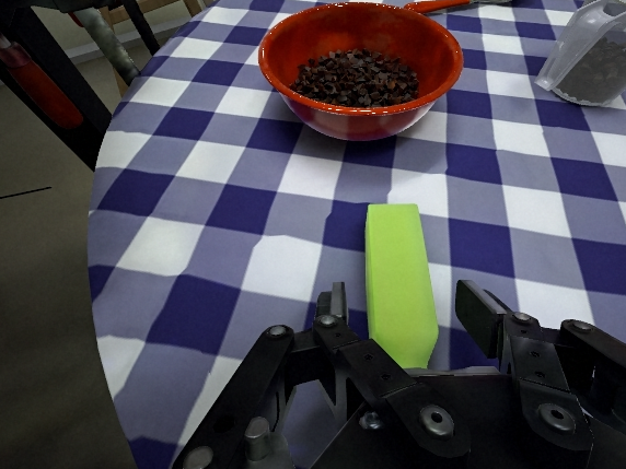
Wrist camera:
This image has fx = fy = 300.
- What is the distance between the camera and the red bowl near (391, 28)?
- Looks like 27.8 centimeters.
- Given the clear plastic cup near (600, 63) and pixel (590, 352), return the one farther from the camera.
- That would be the clear plastic cup near (600, 63).
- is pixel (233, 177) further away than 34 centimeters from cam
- No.
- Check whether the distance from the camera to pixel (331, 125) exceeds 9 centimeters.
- Yes.
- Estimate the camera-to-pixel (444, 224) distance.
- That's 21.3 centimeters.
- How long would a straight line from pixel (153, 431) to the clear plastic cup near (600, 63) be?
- That's roughly 41.4 centimeters.
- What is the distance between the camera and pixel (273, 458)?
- Its depth is about 7.4 centimeters.
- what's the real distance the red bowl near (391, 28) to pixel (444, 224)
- Estimated: 20.3 centimeters.
